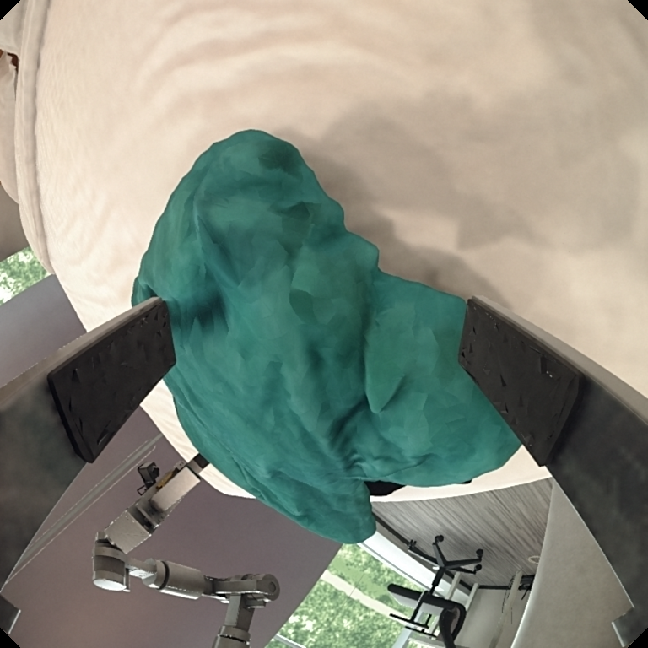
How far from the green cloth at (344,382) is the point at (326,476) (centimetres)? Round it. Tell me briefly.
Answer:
approx 10 centimeters
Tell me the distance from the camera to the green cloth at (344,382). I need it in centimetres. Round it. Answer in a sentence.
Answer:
The green cloth at (344,382) sits about 15 centimeters away.
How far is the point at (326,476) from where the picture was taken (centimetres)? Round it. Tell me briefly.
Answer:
Roughly 20 centimeters from the viewpoint.
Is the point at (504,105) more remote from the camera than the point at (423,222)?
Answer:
no
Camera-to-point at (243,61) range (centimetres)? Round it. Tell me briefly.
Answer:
16 centimeters.
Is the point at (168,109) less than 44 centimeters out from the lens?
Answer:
yes
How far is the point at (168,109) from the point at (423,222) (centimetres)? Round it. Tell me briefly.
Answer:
Straight line: 26 centimeters.
